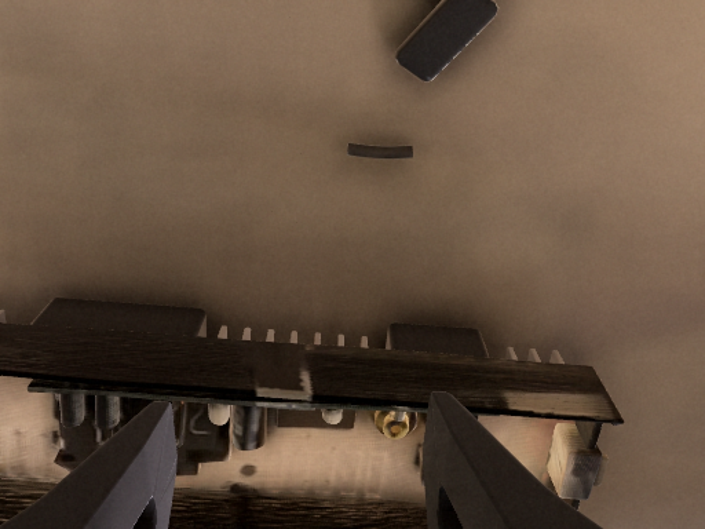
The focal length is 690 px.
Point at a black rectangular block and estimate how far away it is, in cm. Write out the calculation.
Position in the image: (445, 37)
Edge pixels: (428, 14), (463, 49)
Span in pixels = sqrt((463 - 428)^2 + (49 - 14)^2) = 49 px
Physical span: about 1.1 cm
Depth = focal length * physical span / span in pixels = 690 * 1.1 / 49 = 15.5 cm
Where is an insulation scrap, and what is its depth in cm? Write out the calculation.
Position in the image: (401, 153)
Edge pixels: (347, 150), (412, 152)
Span in pixels = sqrt((412 - 347)^2 + (152 - 150)^2) = 65 px
Physical span: about 1.6 cm
Depth = focal length * physical span / span in pixels = 690 * 1.6 / 65 = 17.0 cm
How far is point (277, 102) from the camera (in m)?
0.169
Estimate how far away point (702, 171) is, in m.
0.176
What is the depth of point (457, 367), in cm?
16.5
